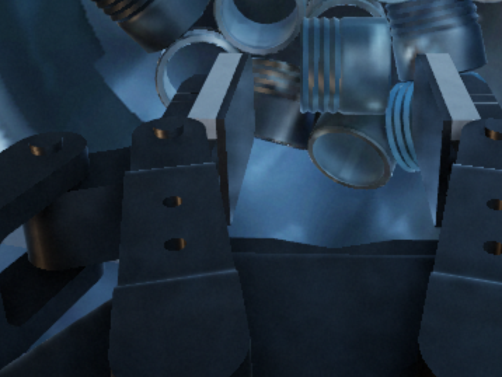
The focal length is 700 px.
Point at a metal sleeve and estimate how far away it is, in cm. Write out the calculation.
Location: (359, 51)
Opposite edges: (345, 17), (345, 113)
Apparent span = 113 - 17 = 96 px
Actual span ~ 2.7 cm
Distance from the camera = focal length * actual span / apparent span = 700 * 2.7 / 96 = 19.7 cm
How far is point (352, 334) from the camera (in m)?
0.073
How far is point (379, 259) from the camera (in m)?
0.084
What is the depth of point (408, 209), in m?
0.222
